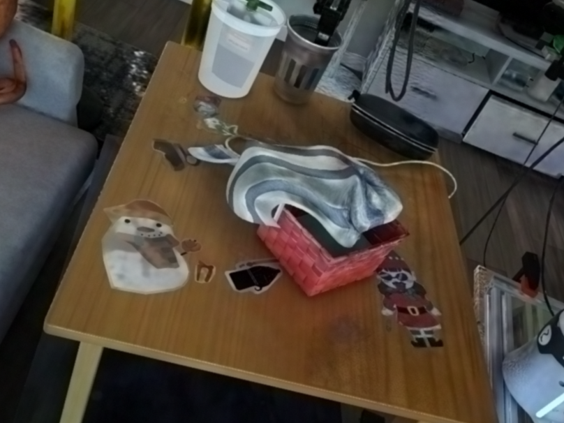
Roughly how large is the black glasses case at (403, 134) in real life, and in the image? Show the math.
Actual size ≈ 15.7 cm
Opposite edges: (353, 105), (435, 152)
Size in the image = sqrt((435 - 353)^2 + (152 - 105)^2) = 95 px
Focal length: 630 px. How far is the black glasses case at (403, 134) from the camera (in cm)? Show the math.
Depth = focal length * actual size / size in the image = 630 * 15.7 / 95 = 104.1 cm
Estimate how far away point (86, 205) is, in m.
1.45
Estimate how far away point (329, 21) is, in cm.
93.9
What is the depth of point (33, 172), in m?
1.45
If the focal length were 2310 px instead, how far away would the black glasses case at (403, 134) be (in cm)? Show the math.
Depth = focal length * actual size / size in the image = 2310 * 15.7 / 95 = 381.8 cm
